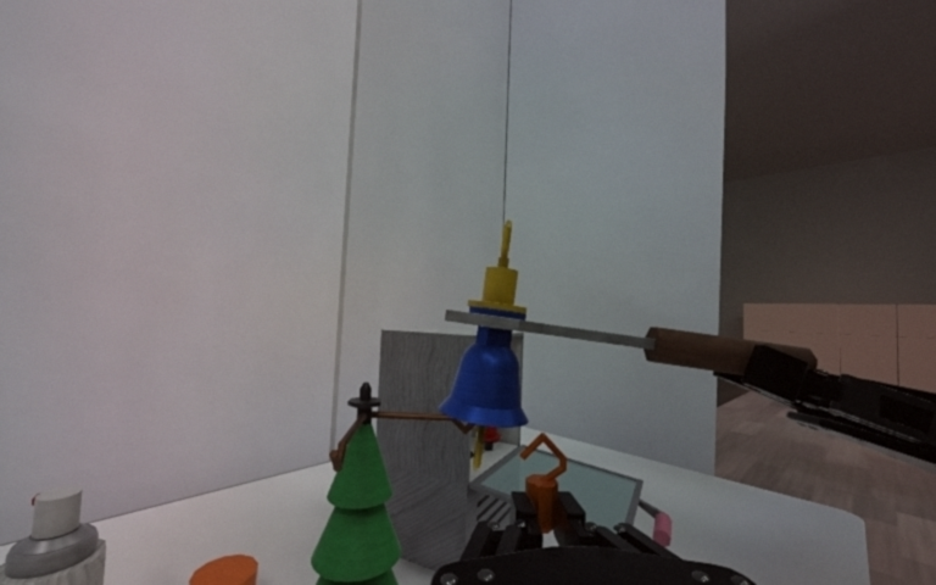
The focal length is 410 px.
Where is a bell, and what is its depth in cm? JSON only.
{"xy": [483, 380], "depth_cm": 17.4}
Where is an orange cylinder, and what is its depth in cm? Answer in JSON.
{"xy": [544, 484], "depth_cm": 16.9}
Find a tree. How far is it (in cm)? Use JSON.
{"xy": [339, 560], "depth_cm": 23.0}
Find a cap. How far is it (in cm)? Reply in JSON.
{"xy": [496, 297], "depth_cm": 18.4}
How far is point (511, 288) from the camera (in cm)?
18.5
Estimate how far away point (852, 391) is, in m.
0.15
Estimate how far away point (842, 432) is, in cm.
17.7
